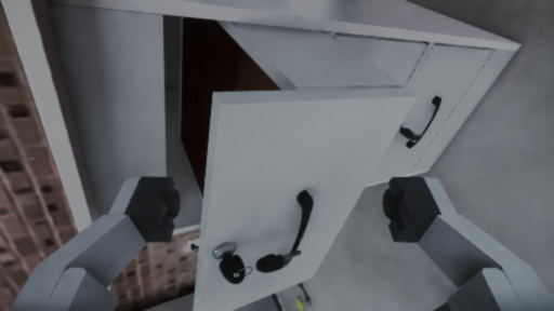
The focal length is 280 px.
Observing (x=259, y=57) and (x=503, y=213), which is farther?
(x=503, y=213)

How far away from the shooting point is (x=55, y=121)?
200 mm

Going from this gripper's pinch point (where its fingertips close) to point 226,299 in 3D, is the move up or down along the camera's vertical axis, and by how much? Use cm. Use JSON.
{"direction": "down", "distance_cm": 15.6}

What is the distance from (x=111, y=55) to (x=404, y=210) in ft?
0.85

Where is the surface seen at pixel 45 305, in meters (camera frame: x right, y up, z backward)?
(-0.055, -0.035, -0.067)

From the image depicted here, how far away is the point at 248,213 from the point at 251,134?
0.08 m

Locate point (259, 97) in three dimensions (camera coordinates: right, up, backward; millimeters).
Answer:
(-11, 35, -173)

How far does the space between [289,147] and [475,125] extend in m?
0.60

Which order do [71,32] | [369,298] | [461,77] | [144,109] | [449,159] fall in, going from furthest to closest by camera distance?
[369,298], [449,159], [461,77], [144,109], [71,32]

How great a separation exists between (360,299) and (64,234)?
110.5 cm

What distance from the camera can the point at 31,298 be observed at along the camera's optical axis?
0.224 ft

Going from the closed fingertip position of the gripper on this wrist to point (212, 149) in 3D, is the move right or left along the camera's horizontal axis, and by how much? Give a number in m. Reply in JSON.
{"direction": "left", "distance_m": 0.043}

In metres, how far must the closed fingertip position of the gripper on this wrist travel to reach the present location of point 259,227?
0.16

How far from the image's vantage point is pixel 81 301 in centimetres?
7.1

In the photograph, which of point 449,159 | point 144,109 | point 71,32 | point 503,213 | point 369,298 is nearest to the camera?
point 71,32

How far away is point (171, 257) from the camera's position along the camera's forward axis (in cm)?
142.1

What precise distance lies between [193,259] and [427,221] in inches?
63.38

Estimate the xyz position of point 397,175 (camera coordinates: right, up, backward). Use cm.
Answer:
(28.6, -4.7, -67.2)

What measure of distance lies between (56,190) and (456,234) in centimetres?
113.0

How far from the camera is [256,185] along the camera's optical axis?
0.710ft

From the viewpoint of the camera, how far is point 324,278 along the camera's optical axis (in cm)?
121.4

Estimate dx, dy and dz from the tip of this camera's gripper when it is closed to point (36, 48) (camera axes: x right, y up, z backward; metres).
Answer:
(-0.145, 0.075, -0.063)

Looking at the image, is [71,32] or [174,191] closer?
[174,191]

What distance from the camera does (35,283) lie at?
71 millimetres

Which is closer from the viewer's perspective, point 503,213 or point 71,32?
point 71,32

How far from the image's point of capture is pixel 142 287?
1477mm

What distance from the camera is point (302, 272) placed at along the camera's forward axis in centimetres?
38.3
